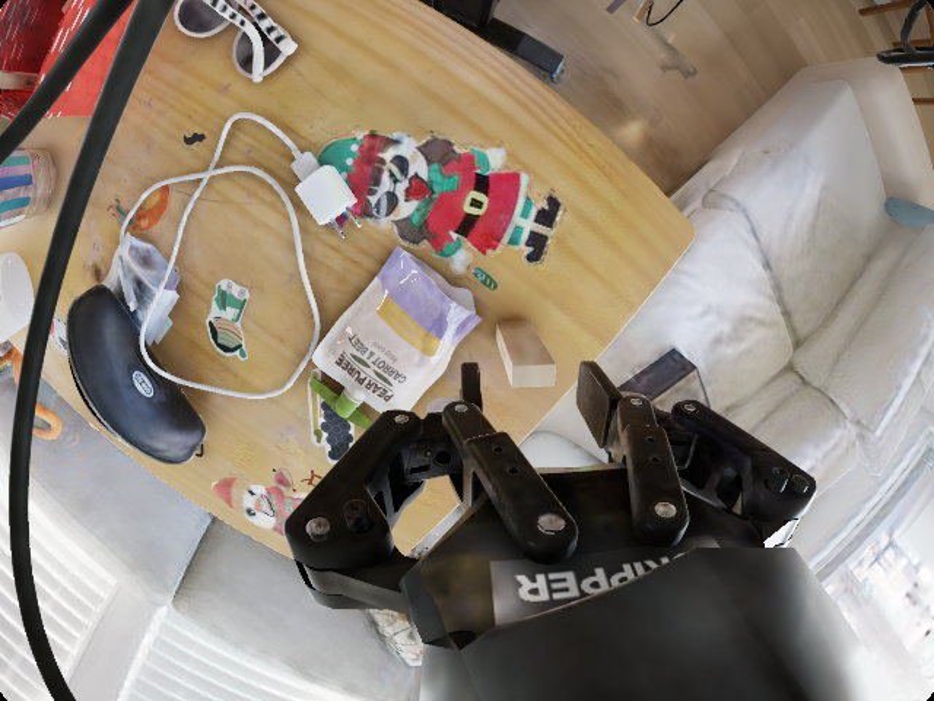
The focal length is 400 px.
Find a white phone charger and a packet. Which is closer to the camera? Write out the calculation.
White phone charger: pixel (334, 194), depth ~ 21.9 cm
Packet: pixel (390, 316), depth ~ 25.7 cm
Depths: 21.9 < 25.7
Closer: white phone charger
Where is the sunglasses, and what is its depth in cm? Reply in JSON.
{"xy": [263, 54], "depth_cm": 19.2}
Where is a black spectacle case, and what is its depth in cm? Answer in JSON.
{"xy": [161, 434], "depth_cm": 23.3}
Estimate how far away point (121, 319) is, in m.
0.224
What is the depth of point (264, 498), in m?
0.343
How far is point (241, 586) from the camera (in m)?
0.911
